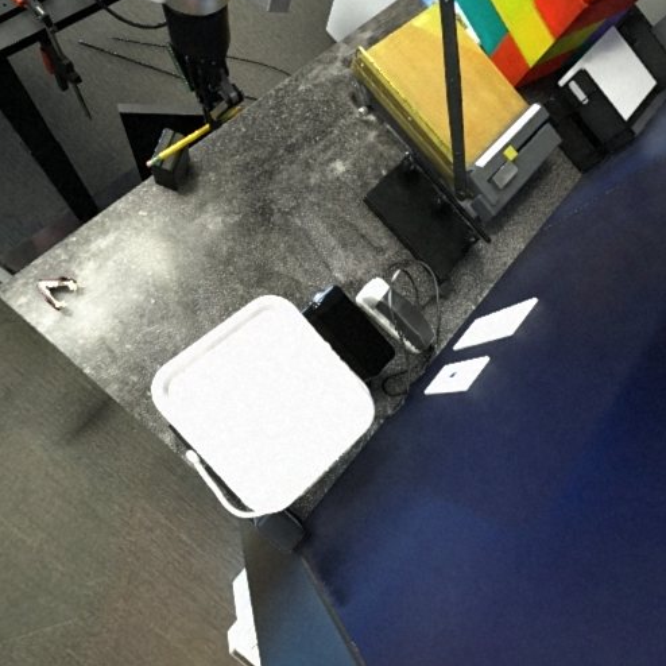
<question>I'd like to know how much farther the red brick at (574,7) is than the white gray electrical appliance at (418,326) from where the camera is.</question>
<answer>About 13.1cm.</answer>
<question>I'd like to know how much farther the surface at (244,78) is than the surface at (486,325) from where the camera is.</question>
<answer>About 109.0cm.</answer>
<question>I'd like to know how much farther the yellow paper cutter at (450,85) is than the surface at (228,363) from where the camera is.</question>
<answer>About 27.5cm.</answer>
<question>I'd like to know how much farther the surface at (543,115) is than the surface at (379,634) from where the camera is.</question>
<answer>About 59.8cm.</answer>
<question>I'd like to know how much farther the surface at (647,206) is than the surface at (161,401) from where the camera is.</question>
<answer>About 20.9cm.</answer>
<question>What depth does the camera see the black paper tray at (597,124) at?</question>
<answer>About 91.5cm.</answer>
